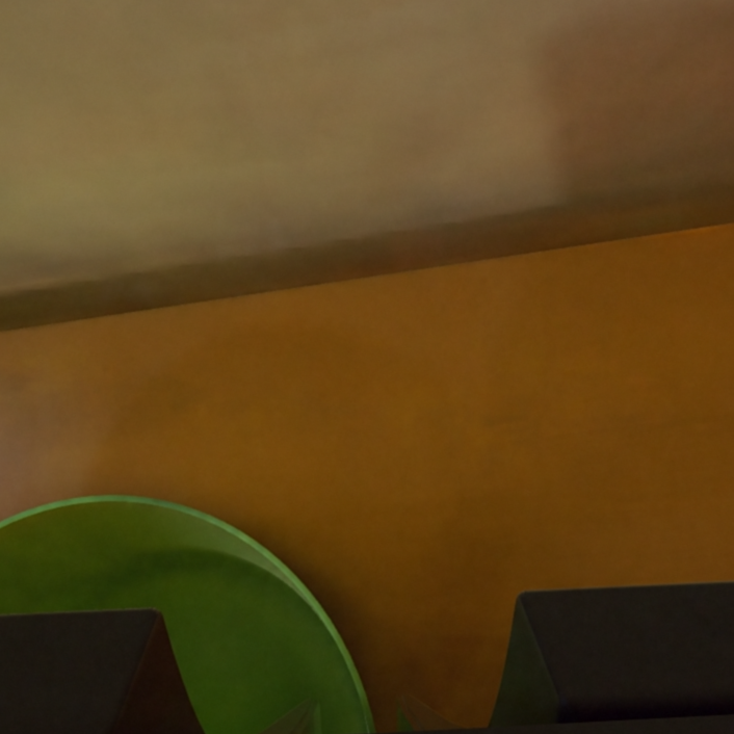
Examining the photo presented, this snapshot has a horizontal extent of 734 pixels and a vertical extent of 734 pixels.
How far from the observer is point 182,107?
0.181 meters

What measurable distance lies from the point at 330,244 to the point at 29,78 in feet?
0.368

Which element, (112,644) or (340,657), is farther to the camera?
(340,657)

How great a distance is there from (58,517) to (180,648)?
0.053 metres

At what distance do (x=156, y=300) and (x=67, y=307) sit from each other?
0.033 m

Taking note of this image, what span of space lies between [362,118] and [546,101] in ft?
0.159

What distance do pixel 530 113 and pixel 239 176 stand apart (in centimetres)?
8.2

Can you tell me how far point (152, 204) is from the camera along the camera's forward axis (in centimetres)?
22.1

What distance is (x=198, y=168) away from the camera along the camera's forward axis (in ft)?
0.677

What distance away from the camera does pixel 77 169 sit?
201 millimetres

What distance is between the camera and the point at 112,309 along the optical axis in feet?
0.948

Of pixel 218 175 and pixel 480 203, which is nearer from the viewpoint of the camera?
pixel 218 175

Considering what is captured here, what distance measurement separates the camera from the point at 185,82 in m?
0.173

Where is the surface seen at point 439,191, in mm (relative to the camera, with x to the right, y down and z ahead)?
(23, -55, 232)

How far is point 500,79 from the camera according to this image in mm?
184

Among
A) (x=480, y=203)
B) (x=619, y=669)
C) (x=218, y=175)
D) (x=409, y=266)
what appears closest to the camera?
(x=619, y=669)

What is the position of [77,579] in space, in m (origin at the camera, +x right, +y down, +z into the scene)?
(-0.077, 0.057, 0.200)

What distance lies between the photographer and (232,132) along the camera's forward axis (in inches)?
7.58

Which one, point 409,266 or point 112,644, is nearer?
point 112,644

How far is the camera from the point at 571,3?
16.2 cm

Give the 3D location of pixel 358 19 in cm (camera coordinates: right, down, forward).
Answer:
(-0.2, -7.5, 16.0)

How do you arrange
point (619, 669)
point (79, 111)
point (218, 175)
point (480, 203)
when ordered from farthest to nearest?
point (480, 203), point (218, 175), point (79, 111), point (619, 669)
